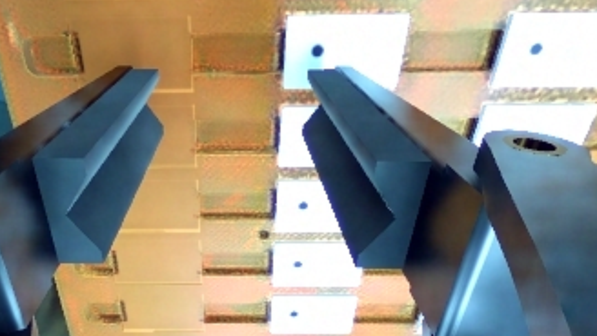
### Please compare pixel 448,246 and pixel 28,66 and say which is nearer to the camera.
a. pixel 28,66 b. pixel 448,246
b. pixel 448,246

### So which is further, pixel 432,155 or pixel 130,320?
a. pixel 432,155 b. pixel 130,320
b. pixel 130,320

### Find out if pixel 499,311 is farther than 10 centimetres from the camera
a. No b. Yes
a. No

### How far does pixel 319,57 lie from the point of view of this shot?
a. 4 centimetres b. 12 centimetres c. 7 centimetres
b. 12 centimetres

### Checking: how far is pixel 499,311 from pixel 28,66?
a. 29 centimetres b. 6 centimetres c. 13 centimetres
c. 13 centimetres

